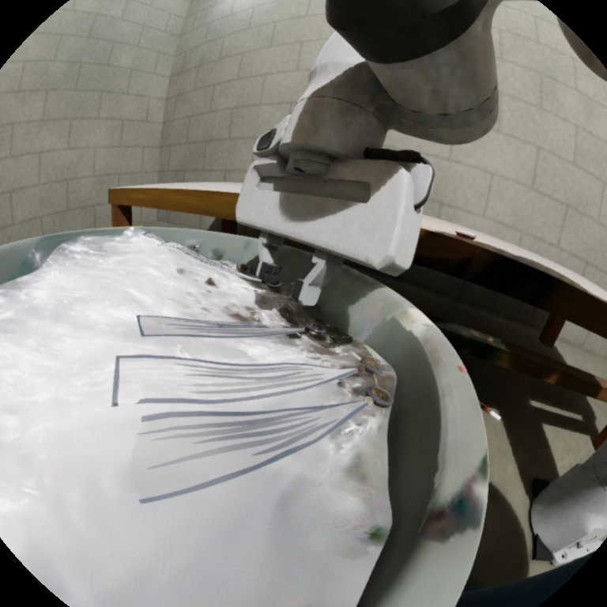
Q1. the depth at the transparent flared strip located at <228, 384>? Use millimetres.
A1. ~132 millimetres

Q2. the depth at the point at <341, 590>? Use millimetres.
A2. ~39 millimetres

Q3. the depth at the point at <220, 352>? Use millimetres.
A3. ~176 millimetres

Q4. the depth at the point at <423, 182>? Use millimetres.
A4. ~147 millimetres

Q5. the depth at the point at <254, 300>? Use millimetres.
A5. ~305 millimetres

